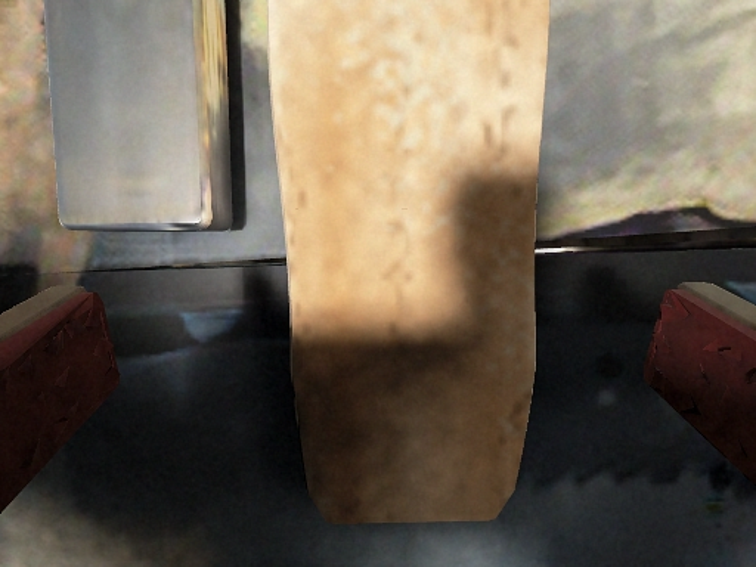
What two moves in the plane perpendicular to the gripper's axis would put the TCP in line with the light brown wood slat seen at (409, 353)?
0.7 cm right, then 2.2 cm down.
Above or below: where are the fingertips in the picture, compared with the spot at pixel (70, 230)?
Below.
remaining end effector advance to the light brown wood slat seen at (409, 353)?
3.1 cm.
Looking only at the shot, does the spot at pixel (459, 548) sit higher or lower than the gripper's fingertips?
Lower.
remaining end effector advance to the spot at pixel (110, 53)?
5.3 cm.
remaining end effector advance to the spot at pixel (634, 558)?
3.3 cm.
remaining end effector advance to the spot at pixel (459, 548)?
3.4 cm.
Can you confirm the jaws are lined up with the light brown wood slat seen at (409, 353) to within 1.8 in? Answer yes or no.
Yes.
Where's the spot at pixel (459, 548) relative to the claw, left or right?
Right.
